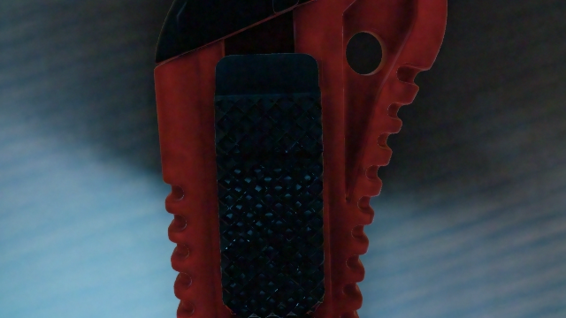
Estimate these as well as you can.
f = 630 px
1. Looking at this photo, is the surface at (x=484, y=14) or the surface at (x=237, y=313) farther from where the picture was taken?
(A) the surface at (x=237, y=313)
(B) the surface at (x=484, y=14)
(B)
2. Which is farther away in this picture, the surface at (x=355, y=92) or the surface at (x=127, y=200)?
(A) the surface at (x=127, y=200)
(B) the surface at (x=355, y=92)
(A)
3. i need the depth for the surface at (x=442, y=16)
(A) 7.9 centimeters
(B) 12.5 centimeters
(A)
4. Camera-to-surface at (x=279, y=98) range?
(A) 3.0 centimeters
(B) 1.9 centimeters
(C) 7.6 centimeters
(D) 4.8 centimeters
(C)
